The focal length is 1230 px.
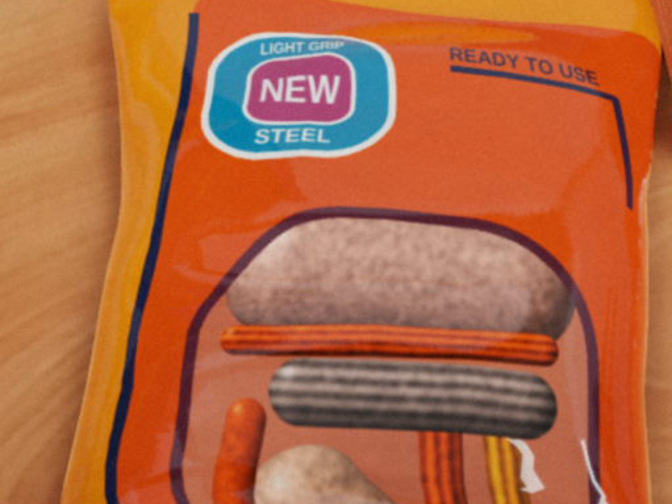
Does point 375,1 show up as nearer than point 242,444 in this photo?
No

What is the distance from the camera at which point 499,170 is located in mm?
140

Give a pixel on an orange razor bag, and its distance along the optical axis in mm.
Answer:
(396, 503), 118 mm

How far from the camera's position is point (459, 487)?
11.9cm

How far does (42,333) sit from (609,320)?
7.2cm

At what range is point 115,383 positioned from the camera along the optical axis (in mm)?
130

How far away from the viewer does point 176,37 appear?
0.161m

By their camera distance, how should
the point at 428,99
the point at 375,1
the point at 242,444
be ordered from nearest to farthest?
the point at 242,444, the point at 428,99, the point at 375,1

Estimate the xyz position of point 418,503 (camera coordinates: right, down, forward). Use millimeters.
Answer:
(8, 24, 118)

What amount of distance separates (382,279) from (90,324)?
0.045 m

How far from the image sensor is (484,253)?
13.3 centimetres

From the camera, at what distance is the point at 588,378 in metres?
0.126

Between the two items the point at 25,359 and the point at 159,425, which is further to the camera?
the point at 25,359

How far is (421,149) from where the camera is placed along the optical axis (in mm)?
141

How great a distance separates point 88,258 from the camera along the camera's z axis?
164 millimetres

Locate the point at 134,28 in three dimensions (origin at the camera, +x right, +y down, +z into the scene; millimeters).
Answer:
(-26, -29, 163)
